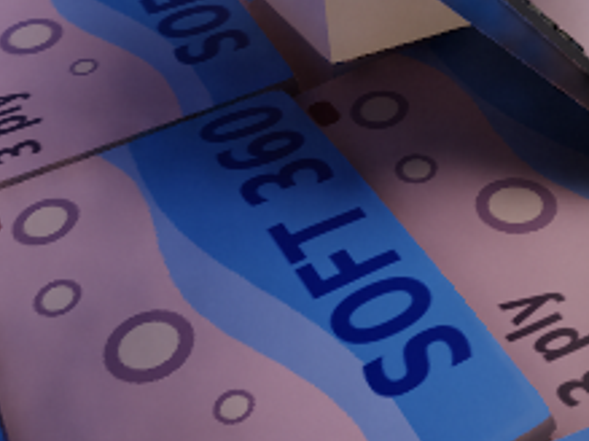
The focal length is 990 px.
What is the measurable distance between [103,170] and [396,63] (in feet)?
0.266

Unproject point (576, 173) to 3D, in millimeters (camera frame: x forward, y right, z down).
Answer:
(222, 64, -11)

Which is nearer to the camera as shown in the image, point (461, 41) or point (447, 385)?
point (447, 385)

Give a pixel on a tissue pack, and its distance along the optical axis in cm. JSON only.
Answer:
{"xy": [73, 44], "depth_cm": 27.7}

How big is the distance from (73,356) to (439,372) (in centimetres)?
7.1

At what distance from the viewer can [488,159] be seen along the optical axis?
0.749 ft

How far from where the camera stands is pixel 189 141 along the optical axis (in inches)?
9.54

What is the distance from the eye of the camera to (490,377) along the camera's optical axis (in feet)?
0.587

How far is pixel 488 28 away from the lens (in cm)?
18.0

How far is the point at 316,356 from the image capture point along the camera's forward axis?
7.40 inches

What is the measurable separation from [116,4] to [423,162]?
0.112 m

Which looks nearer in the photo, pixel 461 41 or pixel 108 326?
pixel 108 326

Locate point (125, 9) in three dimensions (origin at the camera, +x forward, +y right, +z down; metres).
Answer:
(0.288, -0.048, -0.060)

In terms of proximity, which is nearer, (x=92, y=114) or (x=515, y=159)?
(x=515, y=159)

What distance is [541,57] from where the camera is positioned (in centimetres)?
18.4

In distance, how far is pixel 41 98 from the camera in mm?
260

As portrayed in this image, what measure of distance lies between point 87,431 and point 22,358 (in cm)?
2.4

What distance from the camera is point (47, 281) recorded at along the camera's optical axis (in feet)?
0.698
